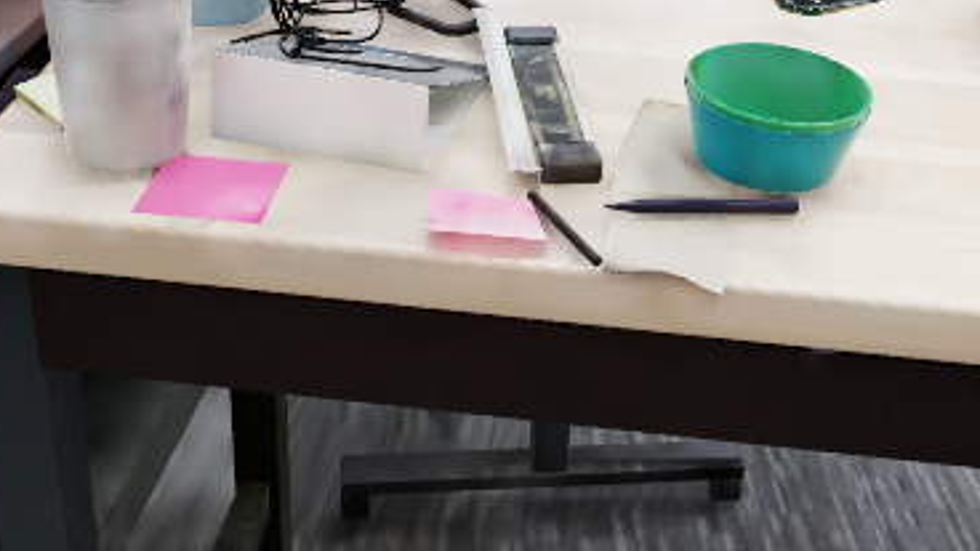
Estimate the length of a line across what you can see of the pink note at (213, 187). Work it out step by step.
Physical size ≈ 7.7 cm
Endpoints: (151, 182), (276, 194)
Apparent size = √((276 − 151)² + (194 − 182)²) = 126 px
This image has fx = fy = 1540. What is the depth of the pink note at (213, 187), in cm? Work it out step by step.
Distance = focal length × physical size / apparent size = 1540 × 7.7 / 126 = 94.1 cm
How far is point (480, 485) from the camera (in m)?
2.136
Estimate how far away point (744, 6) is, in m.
1.242
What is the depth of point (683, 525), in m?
2.191
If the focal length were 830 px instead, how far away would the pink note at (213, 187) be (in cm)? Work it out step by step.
Distance = focal length × physical size / apparent size = 830 × 7.7 / 126 = 50.7 cm
